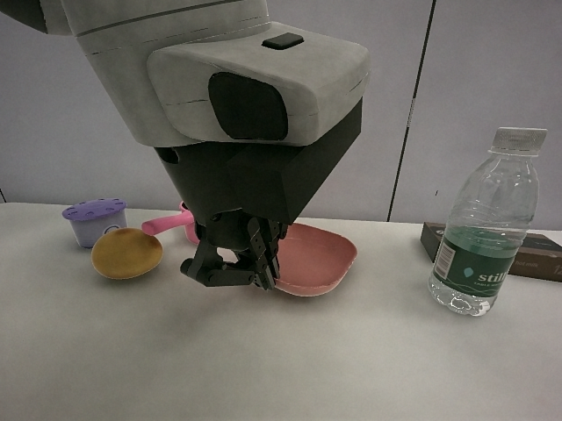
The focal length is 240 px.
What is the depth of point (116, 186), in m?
0.477
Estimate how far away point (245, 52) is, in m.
0.085
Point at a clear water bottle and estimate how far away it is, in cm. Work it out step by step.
Pixel: (467, 282)
Edge pixels: (450, 309), (517, 154)
Size in pixels = √((517 - 450)² + (309 - 154)²) = 169 px
Real size ≈ 15.4 cm
Depth = focal length × real size / size in pixels = 240 × 15.4 / 169 = 21.9 cm
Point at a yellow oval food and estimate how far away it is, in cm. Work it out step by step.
Pixel: (136, 251)
Edge pixels: (127, 227), (127, 278)
Size in pixels = 278 - 227 = 51 px
Real size ≈ 6.0 cm
Depth = focal length × real size / size in pixels = 240 × 6.0 / 51 = 28.2 cm
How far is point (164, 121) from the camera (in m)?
0.104
